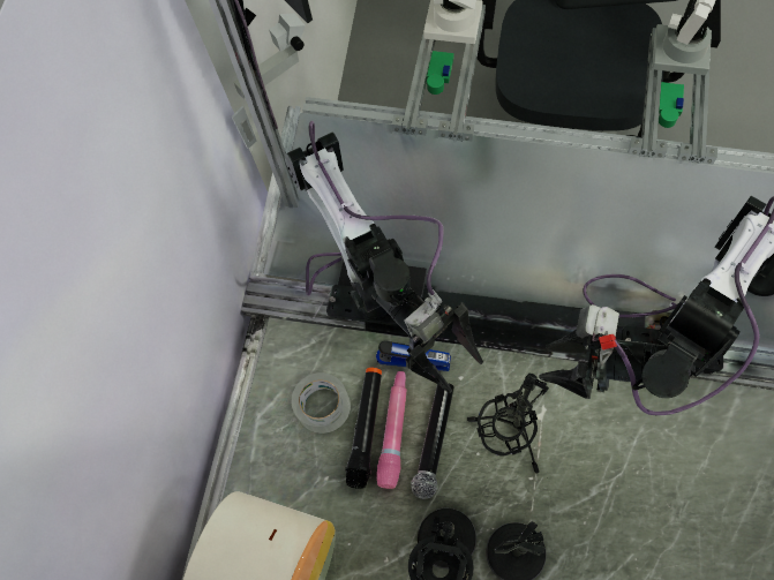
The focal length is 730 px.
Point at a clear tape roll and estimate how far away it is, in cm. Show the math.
Pixel: (343, 398)
Opposite edges: (307, 376), (334, 429)
Size in the image = √((334 - 307)² + (429 - 376)²) = 59 px
Real size ≈ 12.0 cm
Depth = focal length · real size / size in the image = 730 · 12.0 / 59 = 148.5 cm
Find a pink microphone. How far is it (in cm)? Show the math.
Pixel: (384, 476)
Opposite edges: (387, 488), (396, 372)
Size in the image = √((396 - 387)² + (488 - 372)²) = 116 px
Real size ≈ 23.8 cm
Depth = focal length · real size / size in the image = 730 · 23.8 / 116 = 149.8 cm
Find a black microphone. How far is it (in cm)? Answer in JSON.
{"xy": [420, 483], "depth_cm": 136.8}
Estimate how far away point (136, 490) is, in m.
1.203
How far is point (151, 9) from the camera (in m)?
1.075
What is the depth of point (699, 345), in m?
0.976
